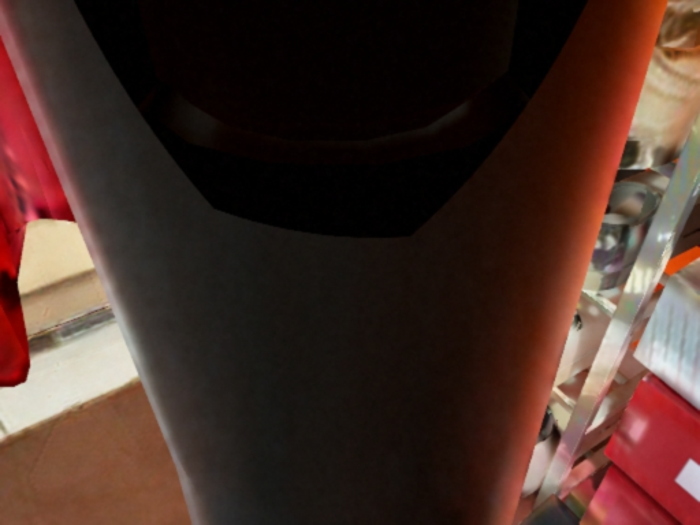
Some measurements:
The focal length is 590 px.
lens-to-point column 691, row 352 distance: 44.3 cm.
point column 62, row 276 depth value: 82.5 cm.
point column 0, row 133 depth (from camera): 30.0 cm.
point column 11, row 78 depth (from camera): 27.7 cm.
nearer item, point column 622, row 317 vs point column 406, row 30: Point column 406, row 30.
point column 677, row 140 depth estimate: 43.2 cm.
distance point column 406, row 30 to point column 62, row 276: 90.1 cm.
